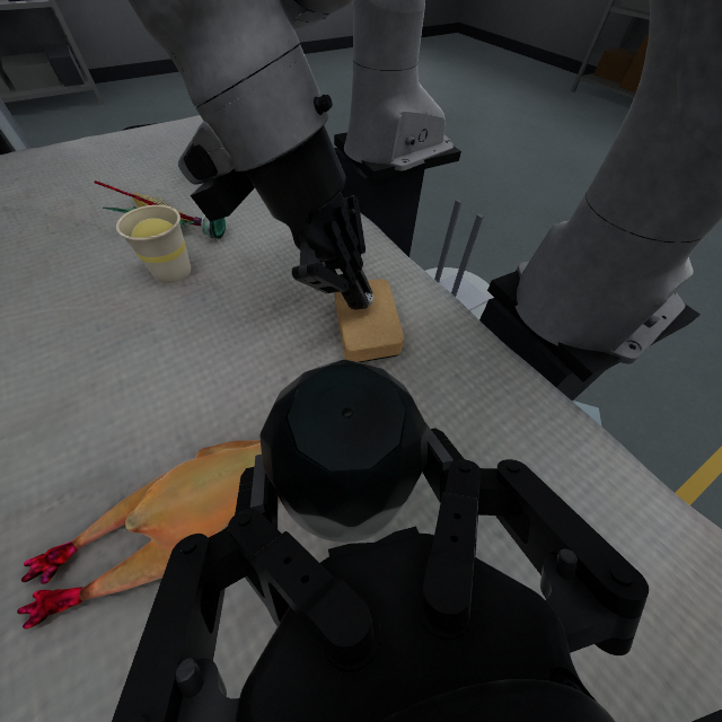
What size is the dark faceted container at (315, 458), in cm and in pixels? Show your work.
Physical size ≈ 7.8 cm
Edges: (305, 372), (388, 526)
Apparent size = √((388 − 305)² + (526 − 372)²) = 175 px
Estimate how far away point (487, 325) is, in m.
0.493
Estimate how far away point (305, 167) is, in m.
0.264
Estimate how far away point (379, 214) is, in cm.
73.3
